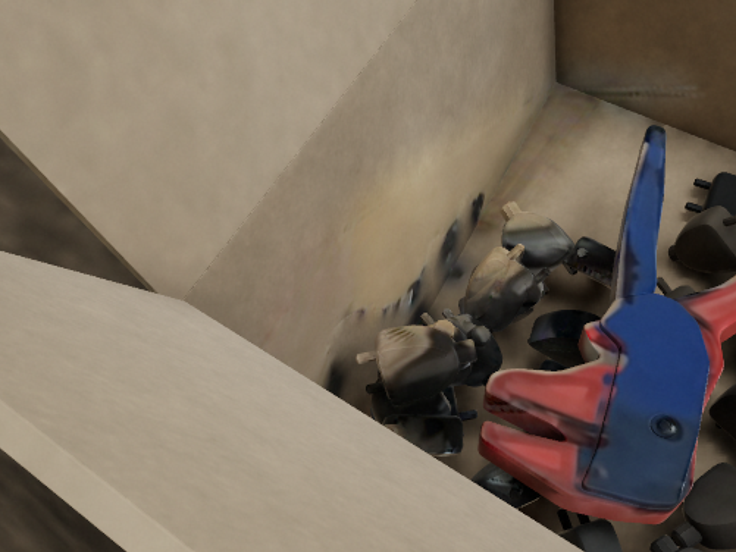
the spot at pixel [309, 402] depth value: 178 mm
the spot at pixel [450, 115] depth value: 342 mm
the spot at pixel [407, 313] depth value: 364 mm
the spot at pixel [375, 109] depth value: 287 mm
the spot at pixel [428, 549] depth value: 118 mm
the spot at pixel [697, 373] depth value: 278 mm
